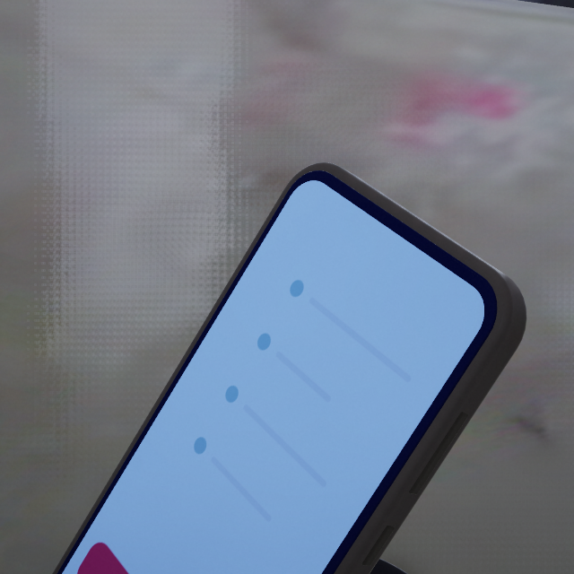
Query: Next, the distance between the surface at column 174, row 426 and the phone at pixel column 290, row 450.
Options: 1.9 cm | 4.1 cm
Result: 4.1 cm
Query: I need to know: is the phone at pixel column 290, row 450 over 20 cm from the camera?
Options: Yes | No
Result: Yes
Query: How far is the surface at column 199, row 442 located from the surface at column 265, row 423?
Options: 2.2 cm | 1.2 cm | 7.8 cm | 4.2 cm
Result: 2.2 cm
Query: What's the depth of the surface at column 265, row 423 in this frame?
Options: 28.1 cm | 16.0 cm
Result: 28.1 cm
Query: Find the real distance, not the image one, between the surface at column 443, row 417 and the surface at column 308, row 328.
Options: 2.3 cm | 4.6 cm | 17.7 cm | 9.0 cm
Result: 4.6 cm
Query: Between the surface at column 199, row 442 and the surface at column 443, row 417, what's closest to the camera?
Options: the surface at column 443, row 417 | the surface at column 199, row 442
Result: the surface at column 443, row 417
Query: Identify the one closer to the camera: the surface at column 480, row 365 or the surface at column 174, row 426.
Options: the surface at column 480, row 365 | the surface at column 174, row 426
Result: the surface at column 480, row 365
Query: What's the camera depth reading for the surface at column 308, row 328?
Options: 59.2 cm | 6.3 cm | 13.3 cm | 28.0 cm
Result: 28.0 cm
